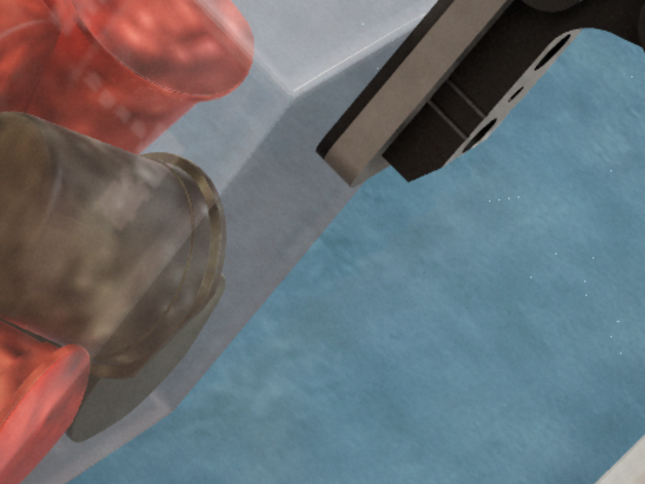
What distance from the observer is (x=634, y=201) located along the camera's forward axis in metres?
0.714

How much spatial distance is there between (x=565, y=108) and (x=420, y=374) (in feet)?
0.426

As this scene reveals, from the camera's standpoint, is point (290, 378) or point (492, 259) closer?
point (290, 378)

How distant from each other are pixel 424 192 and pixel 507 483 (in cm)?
8.2

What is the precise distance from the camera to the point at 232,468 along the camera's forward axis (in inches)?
22.03

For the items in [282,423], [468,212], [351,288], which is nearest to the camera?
[282,423]

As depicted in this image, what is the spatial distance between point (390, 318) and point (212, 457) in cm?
7.6

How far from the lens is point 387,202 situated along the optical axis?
65.1cm

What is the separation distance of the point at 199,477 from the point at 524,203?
0.156m

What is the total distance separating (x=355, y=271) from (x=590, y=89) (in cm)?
13.3

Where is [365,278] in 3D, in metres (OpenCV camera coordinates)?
(0.009, 0.008, 0.627)

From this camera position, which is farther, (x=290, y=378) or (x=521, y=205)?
(x=521, y=205)

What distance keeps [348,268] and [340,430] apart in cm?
5.0

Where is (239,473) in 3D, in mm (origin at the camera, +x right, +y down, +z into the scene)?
(-15, 42, 560)

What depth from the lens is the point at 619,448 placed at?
639mm

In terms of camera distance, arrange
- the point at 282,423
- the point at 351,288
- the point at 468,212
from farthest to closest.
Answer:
the point at 468,212
the point at 351,288
the point at 282,423

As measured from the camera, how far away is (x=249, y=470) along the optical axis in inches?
22.12

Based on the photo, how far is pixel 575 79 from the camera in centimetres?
73.7

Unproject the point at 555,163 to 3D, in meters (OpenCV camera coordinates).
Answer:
(0.054, -0.018, 0.704)

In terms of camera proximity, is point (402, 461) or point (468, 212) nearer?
point (402, 461)

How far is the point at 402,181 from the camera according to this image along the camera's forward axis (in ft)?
2.167

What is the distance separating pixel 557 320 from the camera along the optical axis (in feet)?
2.161

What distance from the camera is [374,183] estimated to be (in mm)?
654
